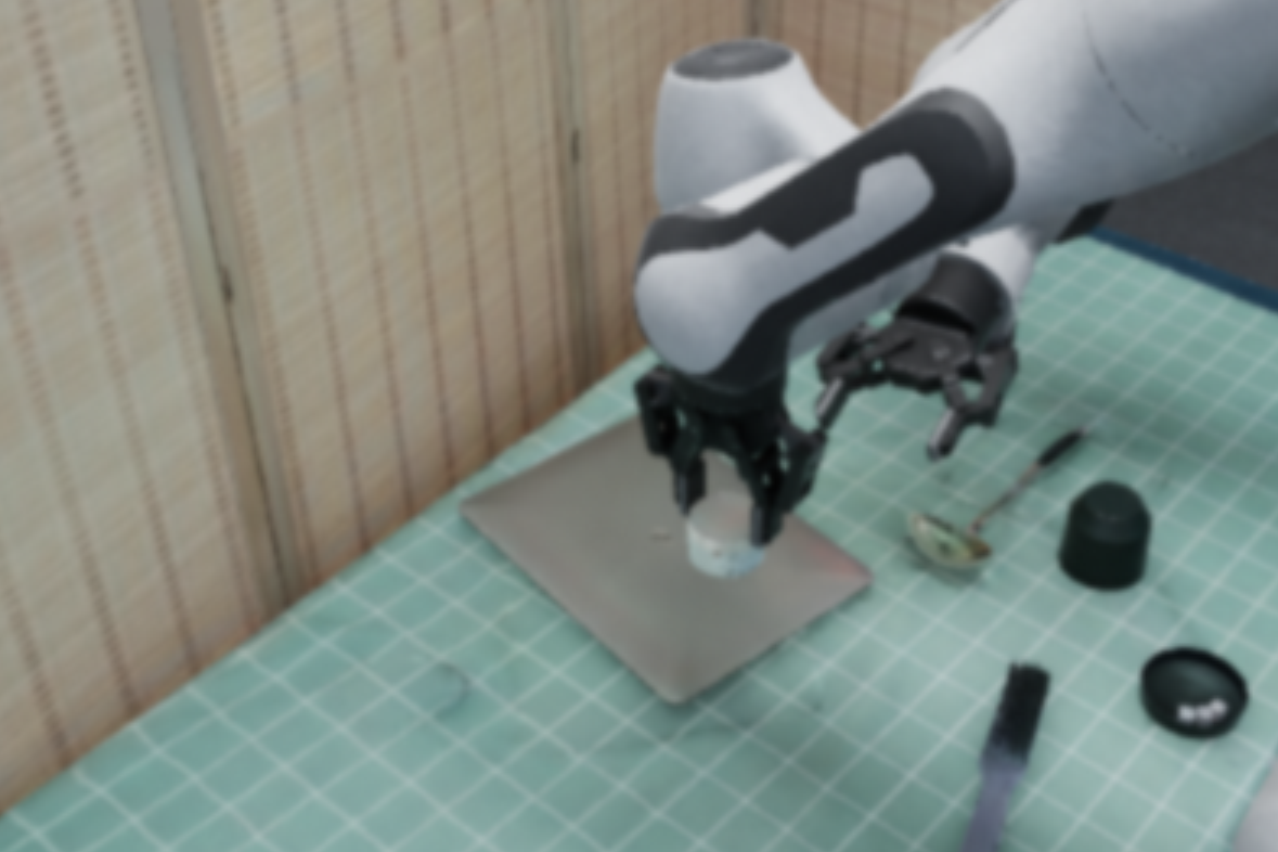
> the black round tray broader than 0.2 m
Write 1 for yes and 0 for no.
0
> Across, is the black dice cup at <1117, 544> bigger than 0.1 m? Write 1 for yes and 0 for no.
0
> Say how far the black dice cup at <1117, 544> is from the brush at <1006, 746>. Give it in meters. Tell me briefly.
I get 0.2 m.
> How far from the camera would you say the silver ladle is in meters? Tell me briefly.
I'd say 1.3 m.
